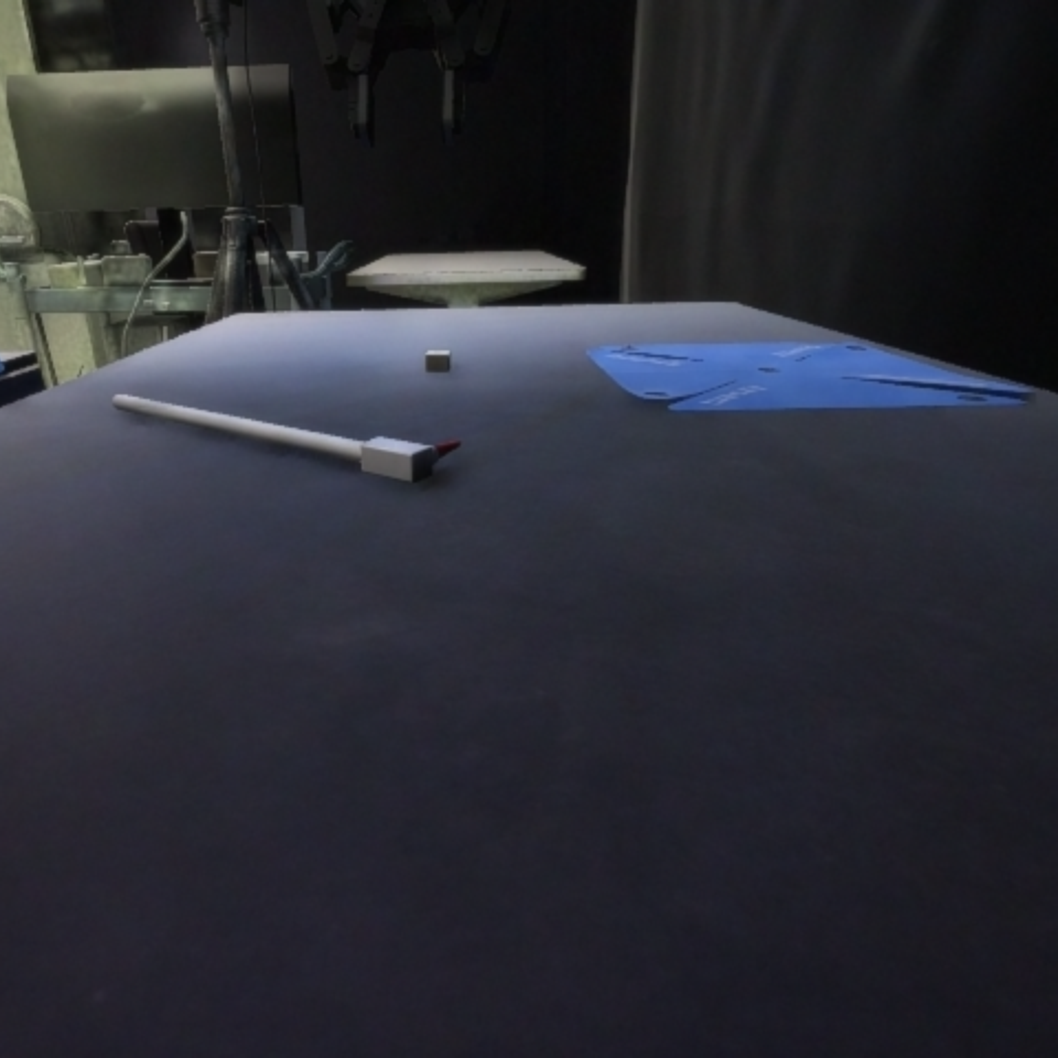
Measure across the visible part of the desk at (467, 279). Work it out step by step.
Real size ~ 59.2 cm
Endpoints: (346, 279), (585, 279)
Size in pixels = 585 - 346 = 239 px
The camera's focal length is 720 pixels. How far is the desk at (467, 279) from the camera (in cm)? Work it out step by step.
Distance from the camera = focal length * real size / size in pixels = 720 * 59.2 / 239 = 178.3 cm
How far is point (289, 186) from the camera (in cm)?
154.5
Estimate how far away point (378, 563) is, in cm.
21.9
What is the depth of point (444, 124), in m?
0.46
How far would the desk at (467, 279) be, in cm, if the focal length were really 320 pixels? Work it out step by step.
Distance from the camera = focal length * real size / size in pixels = 320 * 59.2 / 239 = 79.3 cm
